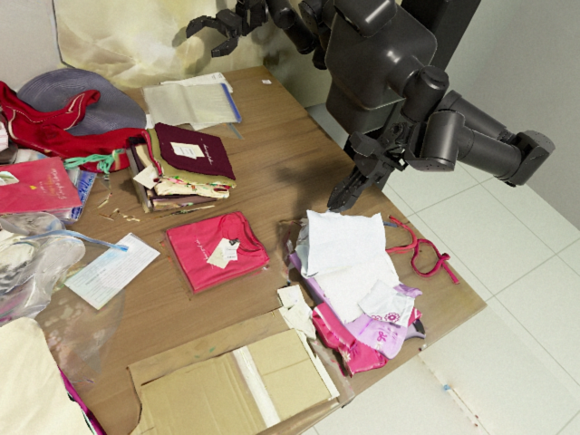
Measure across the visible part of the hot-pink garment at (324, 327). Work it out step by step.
Actual size ≈ 23.8 cm
Endpoints: (297, 303), (369, 369)
Size in the image = √((369 − 297)² + (369 − 303)²) = 98 px
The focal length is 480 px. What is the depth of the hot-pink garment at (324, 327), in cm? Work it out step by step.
Distance from the camera = focal length × actual size / size in the image = 480 × 23.8 / 98 = 116.6 cm
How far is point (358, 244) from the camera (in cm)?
126.0
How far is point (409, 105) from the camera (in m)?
1.29
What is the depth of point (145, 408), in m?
0.99
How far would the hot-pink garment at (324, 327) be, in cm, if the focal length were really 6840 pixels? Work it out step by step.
Distance from the camera = focal length × actual size / size in the image = 6840 × 23.8 / 98 = 1661.1 cm
